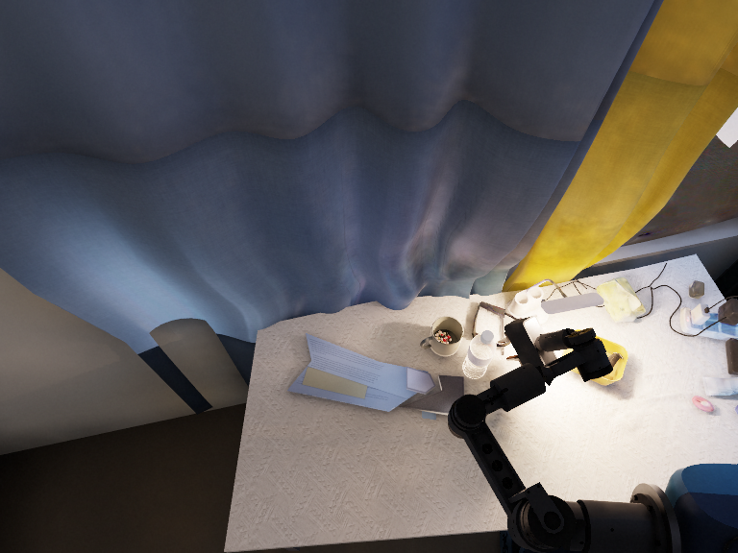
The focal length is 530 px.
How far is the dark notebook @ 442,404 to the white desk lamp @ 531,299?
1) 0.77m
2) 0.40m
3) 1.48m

2) 0.40m

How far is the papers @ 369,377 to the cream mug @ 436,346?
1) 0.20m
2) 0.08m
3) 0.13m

1) 0.20m

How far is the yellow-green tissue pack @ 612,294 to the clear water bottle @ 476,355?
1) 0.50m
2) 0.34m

1) 0.50m

